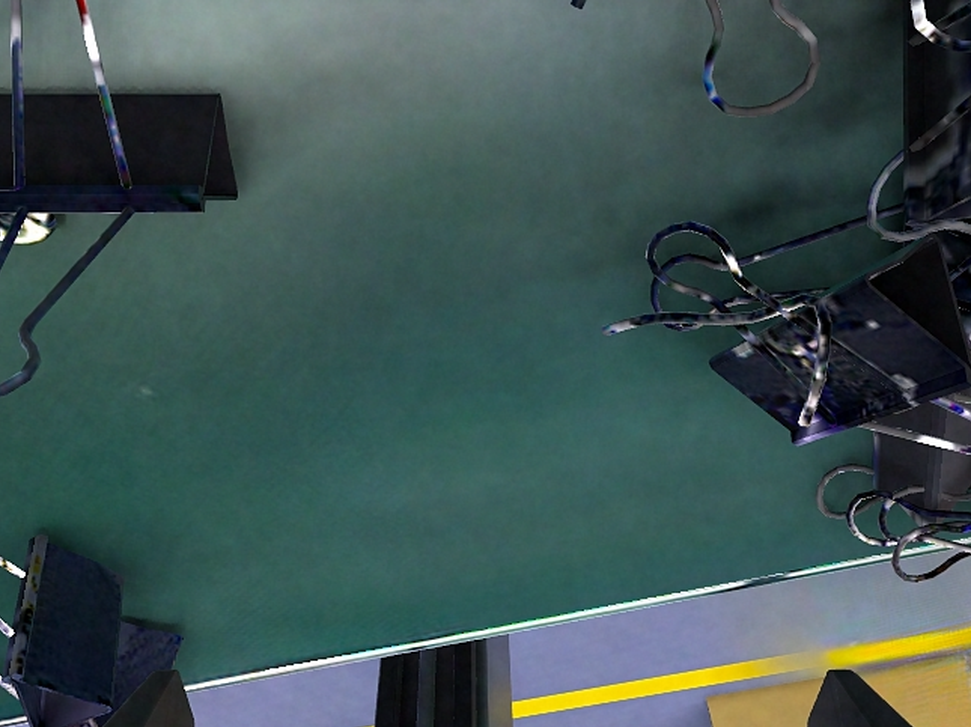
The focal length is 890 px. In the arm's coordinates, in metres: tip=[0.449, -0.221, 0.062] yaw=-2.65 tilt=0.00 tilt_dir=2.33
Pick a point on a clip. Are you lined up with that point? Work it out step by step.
Clip: at (887, 324)
Where the gripper would land: (486, 270)
Error right in the image ≈ 0.079 m
Error up in the image ≈ 0.013 m, after correcting for the viewing angle (in raw pixels, the point is below the landing spot)
Image right, in the arm's axes = (cos(yaw), sin(yaw)) = (cos(-2.65), sin(-2.65)) = (-0.882, -0.472)
Image up, in the arm's axes = (-sin(yaw), cos(yaw)) = (0.472, -0.882)
Move = error right × image right + error up × image up = 0.079 × (-0.882, -0.472) + 0.013 × (0.472, -0.882) = (-0.064, -0.049) m
Goal = tip + move = (0.449, -0.221) + (-0.064, -0.049) = (0.385, -0.270) m
Length of the move = √((-0.064)² + (-0.049)²) = 0.081 m
Lined up (within 0.02 m)? 0.081 ≥ 0.02, so no
